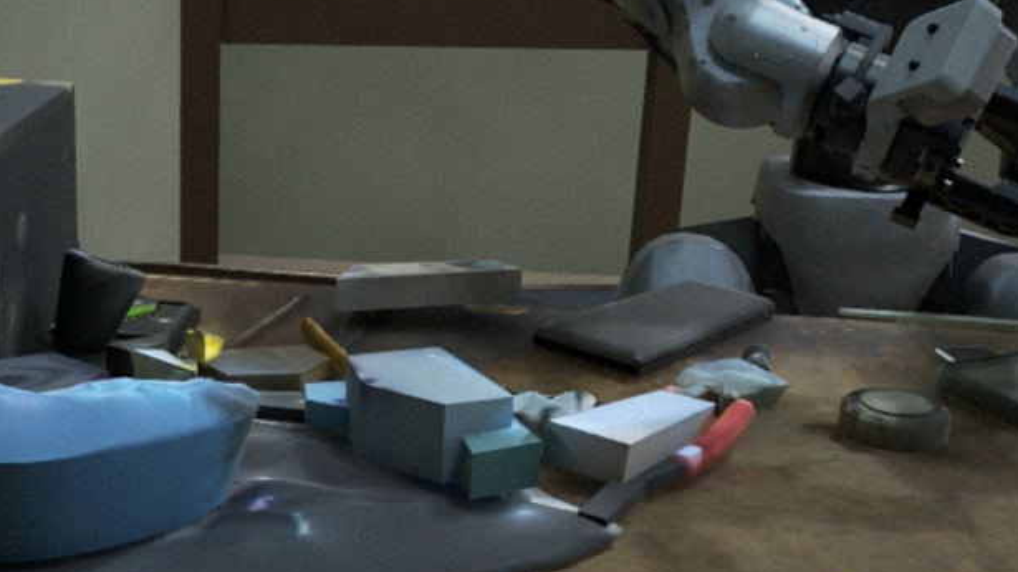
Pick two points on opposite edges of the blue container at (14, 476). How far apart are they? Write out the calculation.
Real size ≈ 6.8 cm
Edges: (59, 390), (66, 555)
Size in the image = √((66 − 59)² + (555 − 390)²) = 165 px
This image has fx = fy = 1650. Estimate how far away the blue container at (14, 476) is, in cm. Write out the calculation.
Depth = focal length × real size ÷ size in the image = 1650 × 6.8 ÷ 165 = 68.0 cm
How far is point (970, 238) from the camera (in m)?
1.167
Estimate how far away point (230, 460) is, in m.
0.703
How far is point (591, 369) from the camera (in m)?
0.932
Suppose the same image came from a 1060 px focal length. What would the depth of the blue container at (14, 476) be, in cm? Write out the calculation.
Depth = focal length × real size ÷ size in the image = 1060 × 6.8 ÷ 165 = 43.7 cm
